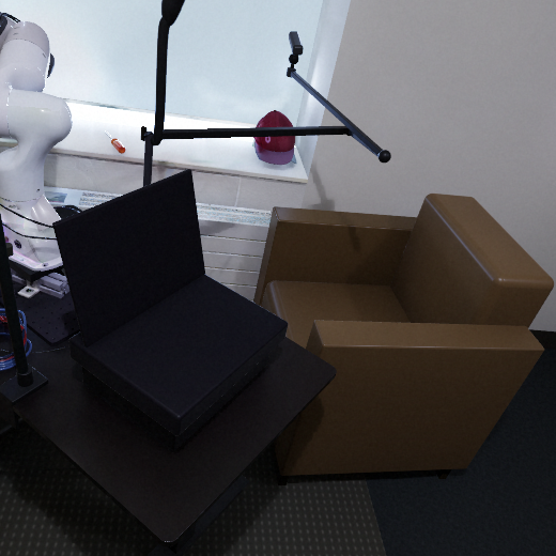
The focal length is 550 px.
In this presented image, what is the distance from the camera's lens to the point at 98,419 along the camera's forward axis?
1092 mm

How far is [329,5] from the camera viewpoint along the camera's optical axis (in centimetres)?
207.2

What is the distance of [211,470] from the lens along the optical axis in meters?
1.049

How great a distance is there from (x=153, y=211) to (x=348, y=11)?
1121mm

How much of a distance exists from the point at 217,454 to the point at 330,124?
1.369m

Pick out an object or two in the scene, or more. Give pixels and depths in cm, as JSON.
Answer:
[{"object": "laptop", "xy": [132, 345], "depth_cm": 108.3}]

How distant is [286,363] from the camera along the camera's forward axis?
1335 mm

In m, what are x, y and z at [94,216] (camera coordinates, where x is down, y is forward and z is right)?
(-0.115, 1.014, -0.344)

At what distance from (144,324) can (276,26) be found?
1521 millimetres

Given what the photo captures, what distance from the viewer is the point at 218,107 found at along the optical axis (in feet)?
7.627

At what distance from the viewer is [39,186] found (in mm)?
1310

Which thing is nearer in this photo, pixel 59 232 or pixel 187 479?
pixel 59 232

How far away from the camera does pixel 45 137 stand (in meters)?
1.221

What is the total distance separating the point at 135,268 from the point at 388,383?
0.859m

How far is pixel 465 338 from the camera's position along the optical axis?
1622mm

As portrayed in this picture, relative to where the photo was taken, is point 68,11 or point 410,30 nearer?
point 410,30

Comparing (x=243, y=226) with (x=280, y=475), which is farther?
(x=243, y=226)

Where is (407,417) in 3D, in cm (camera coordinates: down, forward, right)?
(44.3, 173.7, 41.0)
